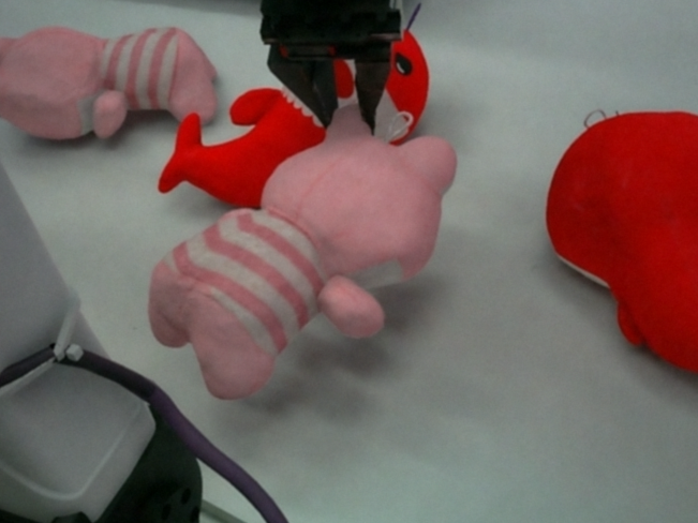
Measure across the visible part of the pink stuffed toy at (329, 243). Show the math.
True size ~ 18.9 cm
Opposite edges: (196, 356), (449, 142)
Size in the image = sqrt((449 - 196)**2 + (356 - 142)**2) = 331 px
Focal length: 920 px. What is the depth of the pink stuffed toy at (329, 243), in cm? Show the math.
Distance from the camera = focal length * true size / size in the image = 920 * 18.9 / 331 = 52.5 cm
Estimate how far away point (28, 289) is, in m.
0.29
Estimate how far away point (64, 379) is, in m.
0.32
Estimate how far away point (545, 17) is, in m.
0.86
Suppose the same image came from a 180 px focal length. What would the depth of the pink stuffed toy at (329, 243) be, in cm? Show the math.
Distance from the camera = focal length * true size / size in the image = 180 * 18.9 / 331 = 10.3 cm
